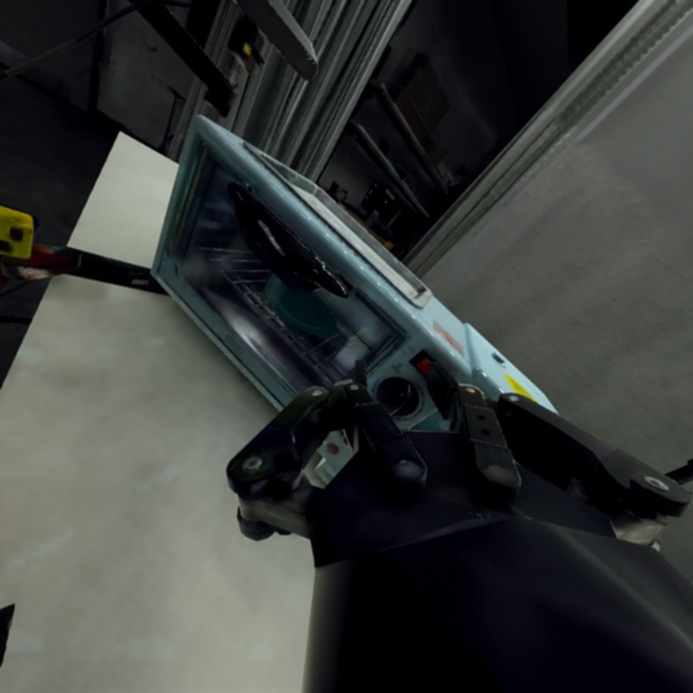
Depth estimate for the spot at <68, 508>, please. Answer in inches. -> roughly 6.0 inches
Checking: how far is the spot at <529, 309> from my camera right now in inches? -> roughly 37.5 inches
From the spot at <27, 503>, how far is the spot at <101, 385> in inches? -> roughly 3.5 inches
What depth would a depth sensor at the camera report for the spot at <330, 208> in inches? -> roughly 13.3 inches
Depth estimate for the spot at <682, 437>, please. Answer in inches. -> roughly 26.3 inches
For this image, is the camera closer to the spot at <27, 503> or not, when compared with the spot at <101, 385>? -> yep
